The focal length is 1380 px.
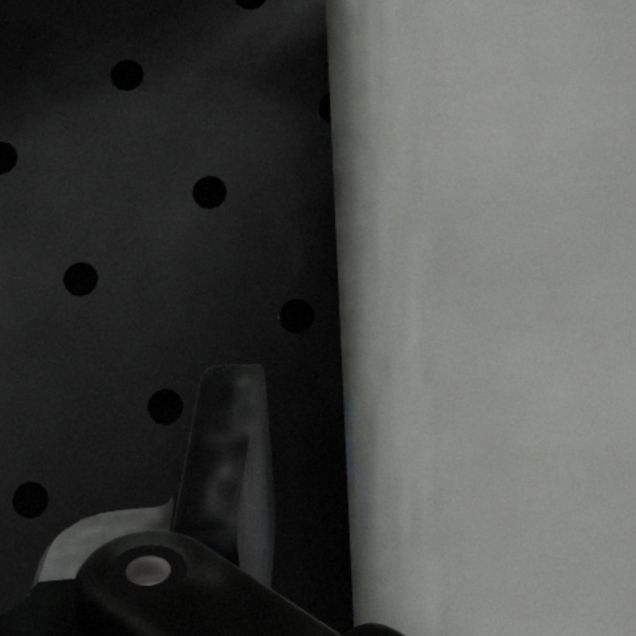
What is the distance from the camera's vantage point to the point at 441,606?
0.138 metres

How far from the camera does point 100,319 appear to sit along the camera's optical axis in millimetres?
224

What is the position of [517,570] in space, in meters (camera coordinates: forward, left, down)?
(0.138, -0.020, 0.025)

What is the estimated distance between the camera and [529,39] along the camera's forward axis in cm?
14.9

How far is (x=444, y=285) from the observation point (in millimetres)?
144

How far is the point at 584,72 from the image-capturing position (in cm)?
14.8

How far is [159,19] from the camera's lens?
9.18 inches

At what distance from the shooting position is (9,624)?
4.61 inches

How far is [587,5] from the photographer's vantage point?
0.489 ft

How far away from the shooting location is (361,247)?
5.78 inches

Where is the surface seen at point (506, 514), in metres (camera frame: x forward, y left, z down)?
(0.139, -0.019, 0.019)

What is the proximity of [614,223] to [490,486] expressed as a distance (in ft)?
0.100

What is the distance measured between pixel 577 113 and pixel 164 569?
67 mm

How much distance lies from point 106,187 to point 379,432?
0.331 feet

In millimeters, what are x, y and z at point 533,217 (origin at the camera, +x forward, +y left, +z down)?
(145, -23, -11)
